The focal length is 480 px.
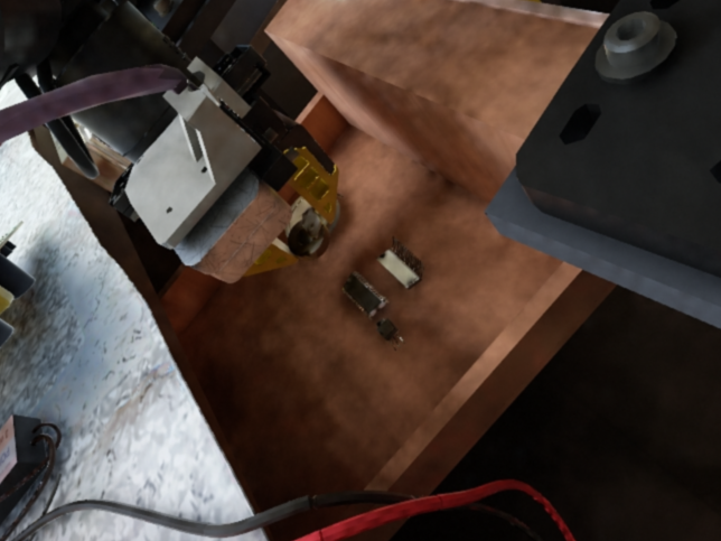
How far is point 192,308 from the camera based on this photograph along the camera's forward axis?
36.4cm

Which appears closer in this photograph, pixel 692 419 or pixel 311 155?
pixel 311 155

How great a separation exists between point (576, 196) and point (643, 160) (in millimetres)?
13

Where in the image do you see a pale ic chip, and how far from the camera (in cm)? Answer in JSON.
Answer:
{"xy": [402, 269], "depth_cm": 26.7}

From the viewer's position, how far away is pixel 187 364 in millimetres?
289

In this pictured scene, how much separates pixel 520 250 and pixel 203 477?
174 mm

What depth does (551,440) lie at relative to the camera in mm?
785

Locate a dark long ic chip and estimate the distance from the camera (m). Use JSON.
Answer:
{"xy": [372, 300], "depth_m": 0.268}

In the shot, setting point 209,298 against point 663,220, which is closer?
point 663,220

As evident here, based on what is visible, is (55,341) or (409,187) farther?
(409,187)

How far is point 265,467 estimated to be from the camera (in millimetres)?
269

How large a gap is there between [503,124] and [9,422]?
231mm

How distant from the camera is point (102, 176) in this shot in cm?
47.2

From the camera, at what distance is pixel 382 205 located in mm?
304

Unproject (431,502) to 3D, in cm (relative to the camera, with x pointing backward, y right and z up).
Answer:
(-12.3, 1.9, -6.1)

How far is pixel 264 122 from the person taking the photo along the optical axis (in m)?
0.226

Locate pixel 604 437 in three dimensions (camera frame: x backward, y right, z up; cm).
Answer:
(-74.4, 38.9, -26.7)

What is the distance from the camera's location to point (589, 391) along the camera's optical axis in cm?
78.4

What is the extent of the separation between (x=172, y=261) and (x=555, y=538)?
0.711 metres
